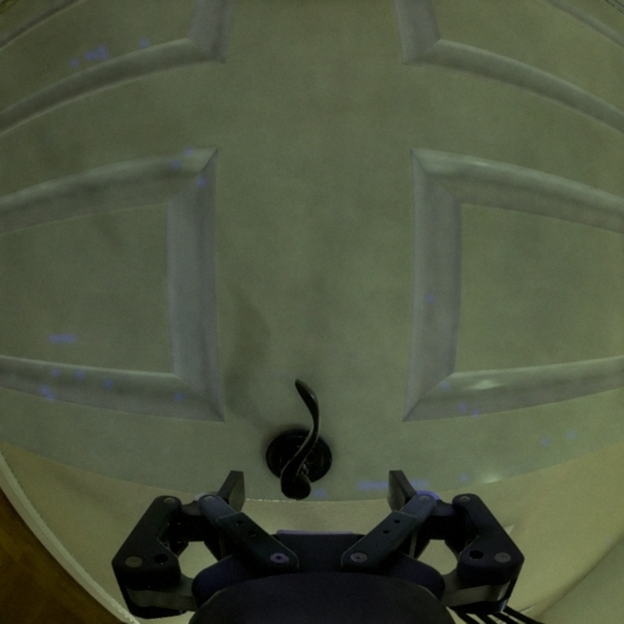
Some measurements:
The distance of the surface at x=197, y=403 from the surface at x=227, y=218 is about 179 mm.
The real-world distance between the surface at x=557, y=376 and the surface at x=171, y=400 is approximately 432 mm.
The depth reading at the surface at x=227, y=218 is 258 mm.
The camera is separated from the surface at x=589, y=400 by 287 mm.
